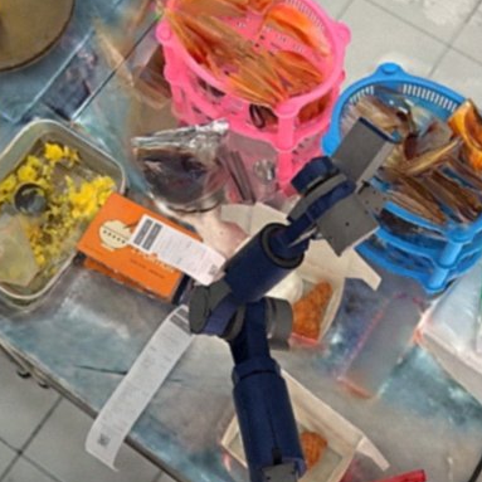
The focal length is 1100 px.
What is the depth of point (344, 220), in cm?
114.9
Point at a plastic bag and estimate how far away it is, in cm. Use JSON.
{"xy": [178, 180], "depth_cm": 185.2}
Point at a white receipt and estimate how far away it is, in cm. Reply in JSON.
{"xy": [156, 351], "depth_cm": 182.4}
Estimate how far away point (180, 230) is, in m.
1.782
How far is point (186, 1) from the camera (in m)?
1.697
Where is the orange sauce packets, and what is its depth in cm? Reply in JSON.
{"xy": [227, 47], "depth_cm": 165.7}
